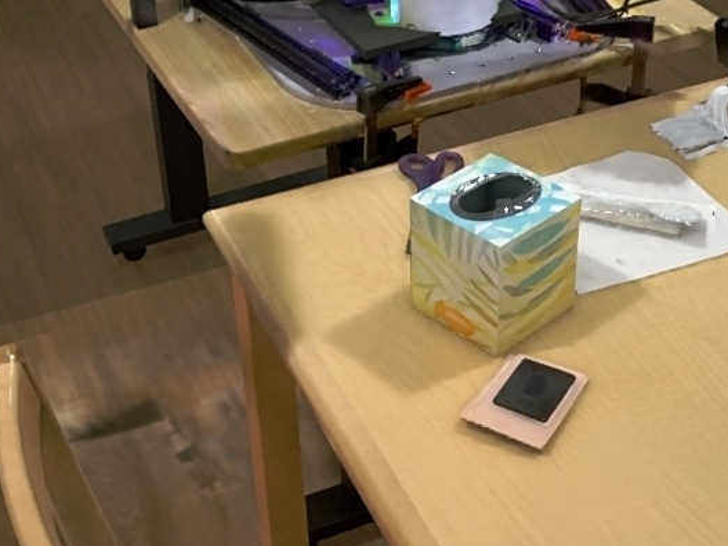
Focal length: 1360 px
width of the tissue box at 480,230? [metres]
In reality, the tissue box at 480,230 is 0.16 metres wide.

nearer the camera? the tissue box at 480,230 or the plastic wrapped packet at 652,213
Of the tissue box at 480,230 and the plastic wrapped packet at 652,213, nearest the camera position is the tissue box.

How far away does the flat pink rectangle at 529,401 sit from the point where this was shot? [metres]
The depth of the flat pink rectangle at 529,401 is 1.18 metres.

